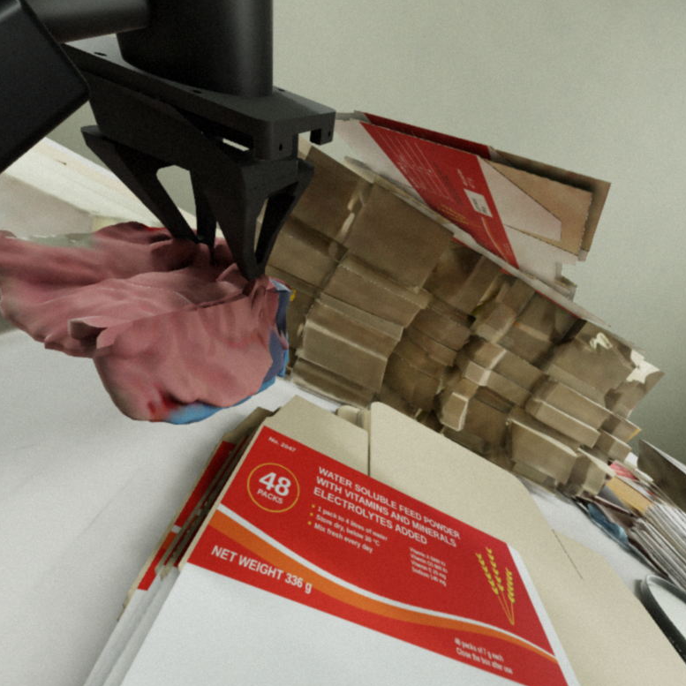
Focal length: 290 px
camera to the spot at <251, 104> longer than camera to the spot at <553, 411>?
No.
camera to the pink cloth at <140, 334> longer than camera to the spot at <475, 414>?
No.
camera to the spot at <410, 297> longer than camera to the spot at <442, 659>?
Yes.
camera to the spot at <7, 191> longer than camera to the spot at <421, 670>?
Yes.
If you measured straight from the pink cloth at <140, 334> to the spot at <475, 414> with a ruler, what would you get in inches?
15.0 inches.
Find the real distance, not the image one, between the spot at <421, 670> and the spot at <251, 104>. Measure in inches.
10.1 inches.
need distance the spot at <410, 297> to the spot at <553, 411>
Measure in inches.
9.8 inches.
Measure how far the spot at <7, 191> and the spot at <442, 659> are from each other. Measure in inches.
17.0 inches.
